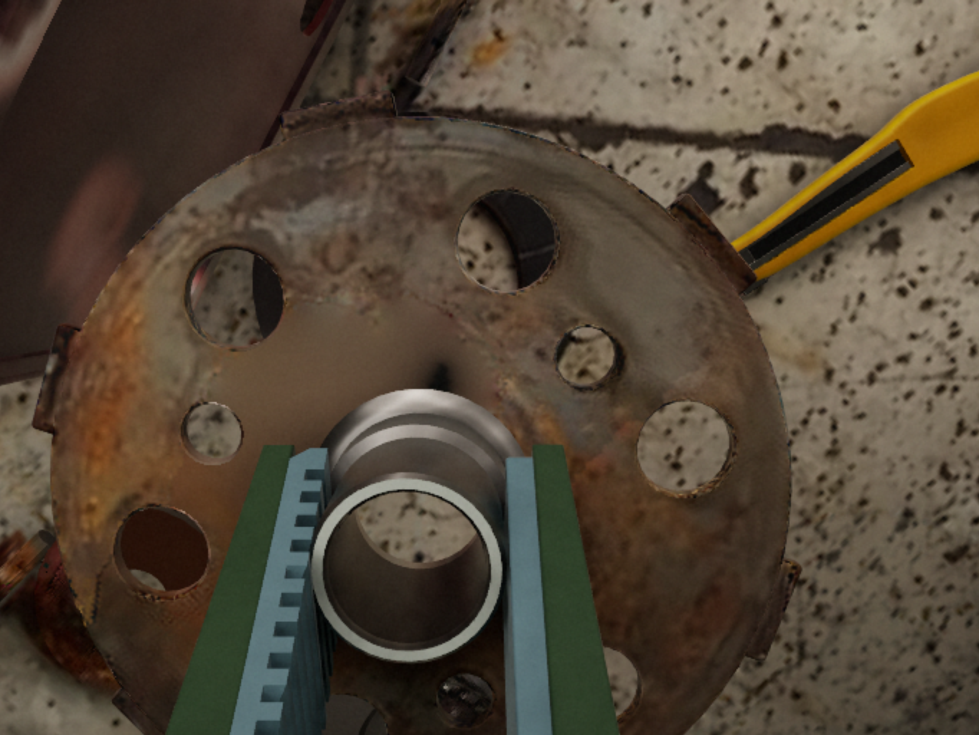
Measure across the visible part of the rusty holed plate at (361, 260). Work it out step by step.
Real size ≈ 9.3 cm
Edges: (57, 542), (779, 390)
Size in pixels = √((779 − 57)² + (542 − 390)²) = 738 px
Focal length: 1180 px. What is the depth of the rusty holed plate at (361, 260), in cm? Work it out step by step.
Distance = focal length × real size ÷ size in pixels = 1180 × 9.3 ÷ 738 = 14.9 cm
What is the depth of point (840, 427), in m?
0.403
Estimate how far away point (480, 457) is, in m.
0.137
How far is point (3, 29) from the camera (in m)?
0.171
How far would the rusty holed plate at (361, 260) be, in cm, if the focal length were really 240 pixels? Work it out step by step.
Distance = focal length × real size ÷ size in pixels = 240 × 9.3 ÷ 738 = 3.0 cm
